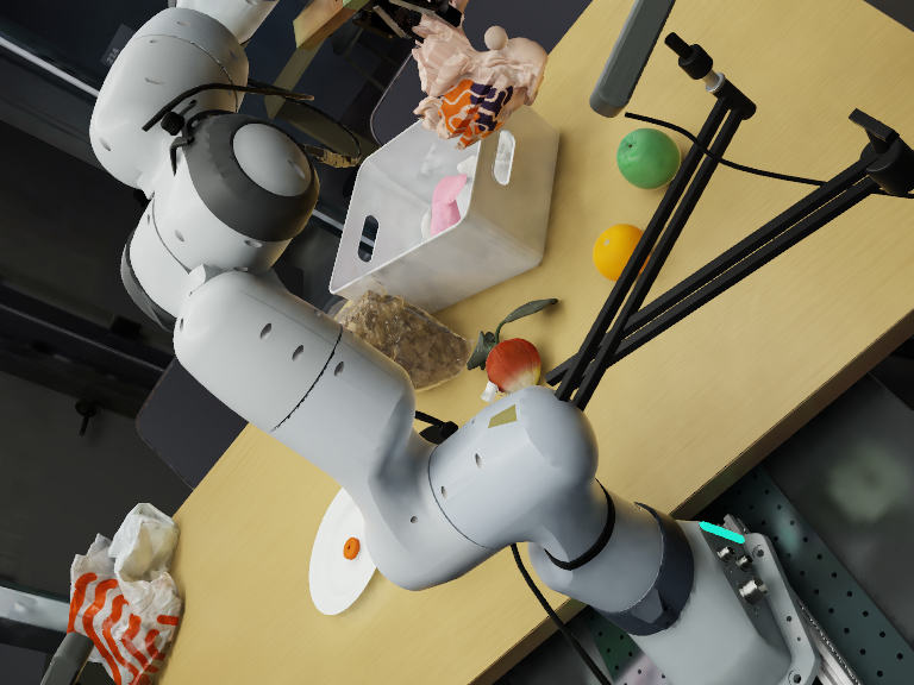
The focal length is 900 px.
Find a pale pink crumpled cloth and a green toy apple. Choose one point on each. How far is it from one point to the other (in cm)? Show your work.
Pale pink crumpled cloth: pixel (481, 105), depth ≈ 116.3 cm
Green toy apple: pixel (649, 146), depth ≈ 116.5 cm
Difference in the image plane ≈ 22.4 cm
Depth difference = 116.5 − 116.3 = 0.2 cm
Distance = √(difference in the image plane² + depth difference²) = √(22.4² + 0.2²) = 22.4 cm
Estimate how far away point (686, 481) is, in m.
0.984
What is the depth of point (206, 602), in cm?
182.4
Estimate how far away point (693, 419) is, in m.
1.010
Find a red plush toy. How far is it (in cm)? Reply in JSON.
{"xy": [499, 358], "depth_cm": 123.1}
